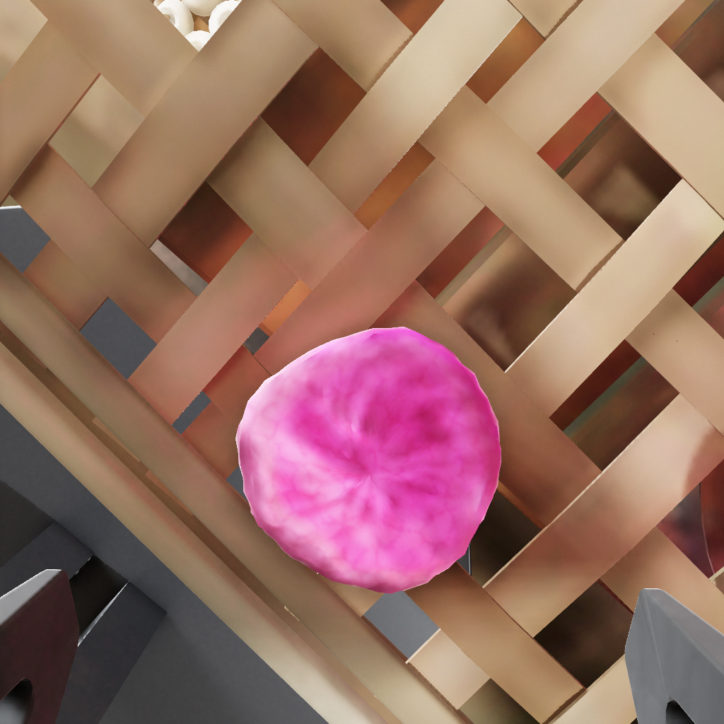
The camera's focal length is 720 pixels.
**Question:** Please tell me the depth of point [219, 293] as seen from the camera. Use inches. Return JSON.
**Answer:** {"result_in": 6.9}

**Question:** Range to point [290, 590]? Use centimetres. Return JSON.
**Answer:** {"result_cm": 18.3}

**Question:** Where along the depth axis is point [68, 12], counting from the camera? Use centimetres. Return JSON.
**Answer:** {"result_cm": 16.6}

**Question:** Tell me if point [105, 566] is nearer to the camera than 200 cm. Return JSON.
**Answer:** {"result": true}

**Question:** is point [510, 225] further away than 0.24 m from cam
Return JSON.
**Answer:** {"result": false}

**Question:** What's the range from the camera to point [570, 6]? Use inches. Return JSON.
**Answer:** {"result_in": 6.3}

